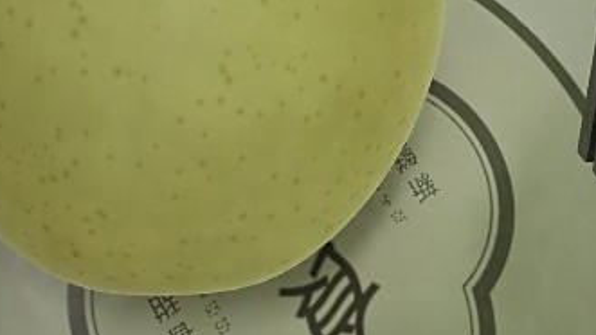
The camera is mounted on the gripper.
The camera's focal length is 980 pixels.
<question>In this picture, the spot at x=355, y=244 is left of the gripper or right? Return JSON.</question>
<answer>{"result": "right"}</answer>
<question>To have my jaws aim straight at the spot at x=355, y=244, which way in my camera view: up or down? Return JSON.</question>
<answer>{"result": "down"}</answer>
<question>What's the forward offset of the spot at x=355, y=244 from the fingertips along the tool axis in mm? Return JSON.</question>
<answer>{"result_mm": 43}</answer>
